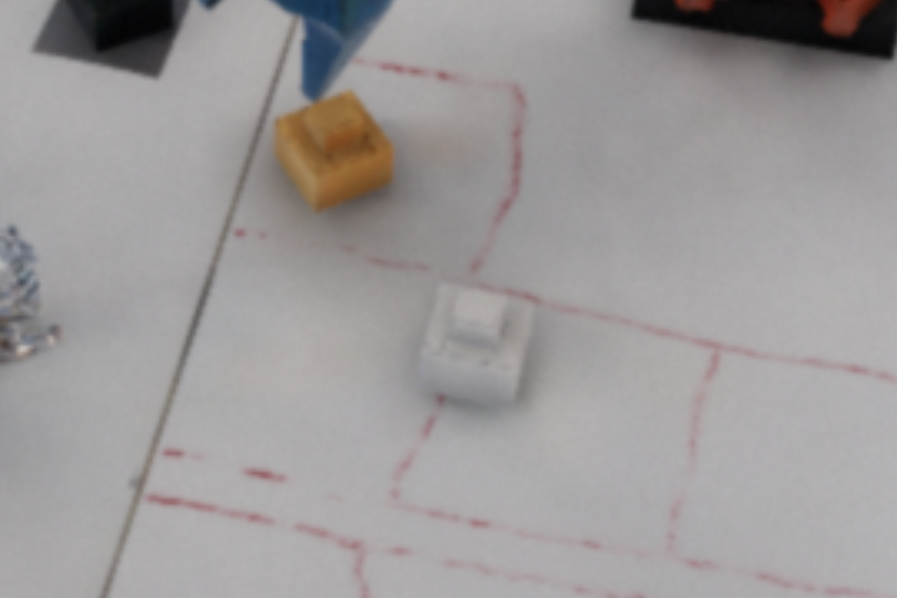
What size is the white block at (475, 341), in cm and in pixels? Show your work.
Physical size ≈ 3.7 cm
Opposite edges: (463, 398), (487, 292)
Size in pixels = √((487 - 463)² + (398 - 292)²) = 109 px
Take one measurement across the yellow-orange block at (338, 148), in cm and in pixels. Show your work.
Physical size ≈ 3.9 cm
Opposite edges: (286, 170), (382, 130)
Size in pixels = √((382 - 286)² + (170 - 130)²) = 104 px
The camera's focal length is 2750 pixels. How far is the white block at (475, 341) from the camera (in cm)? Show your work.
Depth = focal length × physical size / size in pixels = 2750 × 3.7 / 109 = 93.3 cm
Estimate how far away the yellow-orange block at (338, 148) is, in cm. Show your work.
Depth = focal length × physical size / size in pixels = 2750 × 3.9 / 104 = 103.1 cm
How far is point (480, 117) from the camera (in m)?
1.024
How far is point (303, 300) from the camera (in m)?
0.963
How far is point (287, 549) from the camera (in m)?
0.890
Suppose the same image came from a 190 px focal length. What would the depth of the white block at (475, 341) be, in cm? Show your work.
Depth = focal length × physical size / size in pixels = 190 × 3.7 / 109 = 6.4 cm
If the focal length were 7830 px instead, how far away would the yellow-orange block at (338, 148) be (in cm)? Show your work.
Depth = focal length × physical size / size in pixels = 7830 × 3.9 / 104 = 293.6 cm
